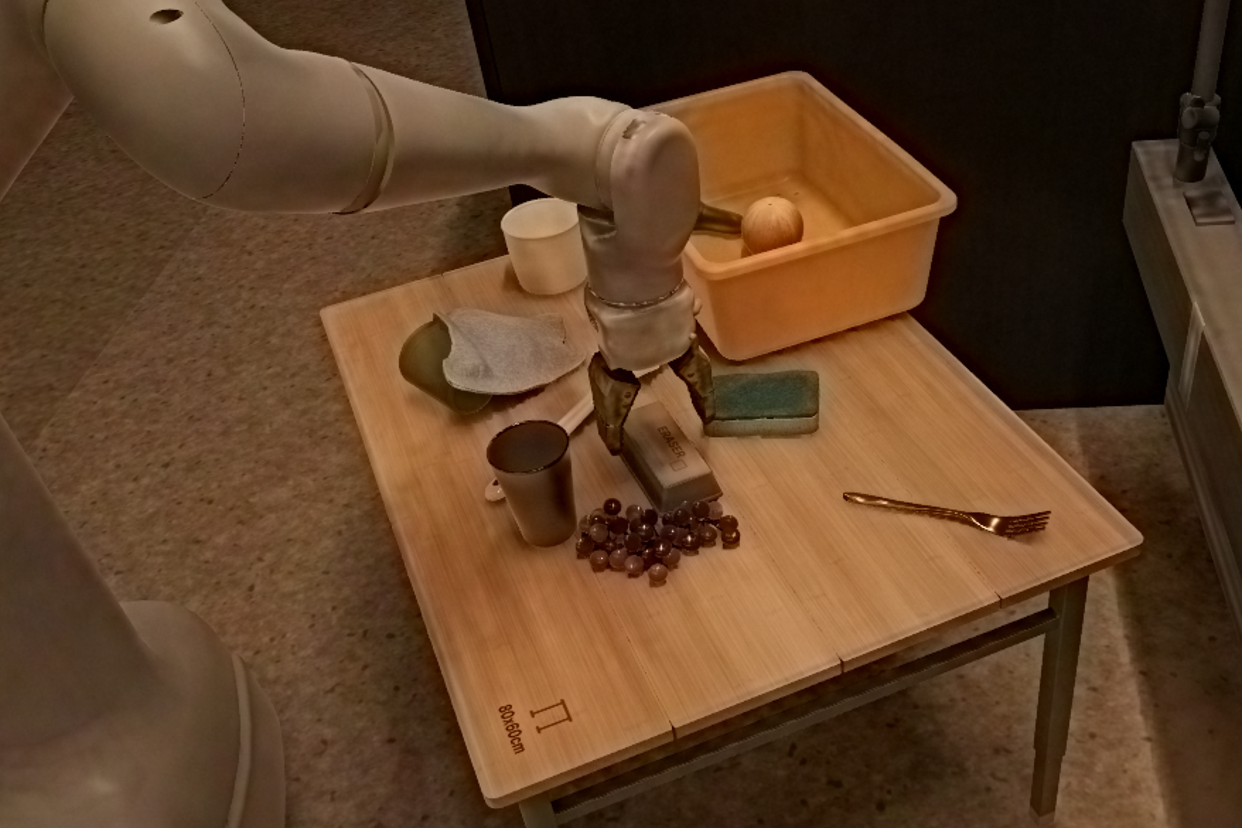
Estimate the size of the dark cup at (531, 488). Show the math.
Real size ~ 11.5 cm
Opposite edges: (525, 420), (537, 547)
Apparent size = sqrt((537 - 525)**2 + (547 - 420)**2) = 128 px
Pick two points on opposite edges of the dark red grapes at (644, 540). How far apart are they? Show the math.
Real size ~ 14.0 cm
Opposite edges: (580, 539), (735, 543)
Apparent size = sqrt((735 - 580)**2 + (543 - 539)**2) = 155 px
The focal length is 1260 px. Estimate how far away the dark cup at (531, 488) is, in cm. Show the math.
Distance from the camera = focal length * real size / apparent size = 1260 * 11.5 / 128 = 113.2 cm
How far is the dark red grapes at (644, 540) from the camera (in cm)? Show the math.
Distance from the camera = focal length * real size / apparent size = 1260 * 14.0 / 155 = 113.8 cm
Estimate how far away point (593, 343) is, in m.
1.397
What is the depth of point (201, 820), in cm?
127.2
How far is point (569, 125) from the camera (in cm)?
94.1
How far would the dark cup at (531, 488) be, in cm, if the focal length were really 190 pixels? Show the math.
Distance from the camera = focal length * real size / apparent size = 190 * 11.5 / 128 = 17.1 cm
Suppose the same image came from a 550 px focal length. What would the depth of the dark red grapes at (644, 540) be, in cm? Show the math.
Distance from the camera = focal length * real size / apparent size = 550 * 14.0 / 155 = 49.7 cm
